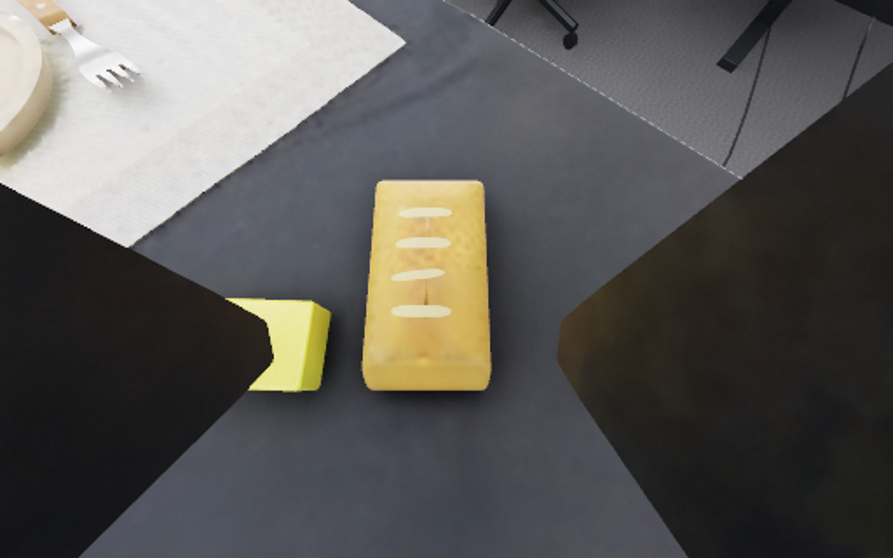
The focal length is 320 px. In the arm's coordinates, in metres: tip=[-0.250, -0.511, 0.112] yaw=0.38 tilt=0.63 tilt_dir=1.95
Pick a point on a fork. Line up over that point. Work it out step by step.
Fork: pixel (98, 60)
Where the gripper would land: (423, 351)
Gap right in the picture: about -0.199 m
Gap up in the picture: about 0.171 m
Picture right, in the arm's axes = (cos(yaw), sin(yaw)) = (cos(0.38), sin(0.38)) = (0.929, 0.371)
Picture up, in the arm's axes = (-sin(yaw), cos(yaw)) = (-0.371, 0.929)
Move = gap right * picture right + gap up * picture up = -0.199 * (0.929, 0.371) + 0.171 * (-0.371, 0.929) = (-0.248, 0.085) m
Target = tip + move = (-0.250, -0.511) + (-0.248, 0.085) = (-0.498, -0.426) m
Distance to move = sqrt((-0.248)^2 + 0.085^2) = 0.262 m
Lined up before moving (within 0.02 m)? 0.262 >= 0.02, so no
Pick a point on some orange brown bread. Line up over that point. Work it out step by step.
Orange brown bread: pixel (431, 295)
Where the gripper would land: (423, 351)
Gap right in the picture: about 0.003 m
Gap up in the picture: about 0.020 m
Picture right, in the arm's axes = (cos(yaw), sin(yaw)) = (cos(0.38), sin(0.38)) = (0.929, 0.371)
Picture up, in the arm's axes = (-sin(yaw), cos(yaw)) = (-0.371, 0.929)
Move = gap right * picture right + gap up * picture up = 0.003 * (0.929, 0.371) + 0.020 * (-0.371, 0.929) = (-0.005, 0.020) m
Target = tip + move = (-0.250, -0.511) + (-0.005, 0.020) = (-0.255, -0.491) m
Distance to move = sqrt((-0.005)^2 + 0.020^2) = 0.021 m
Lined up before moving (within 0.02 m)? 0.021 >= 0.02, so no
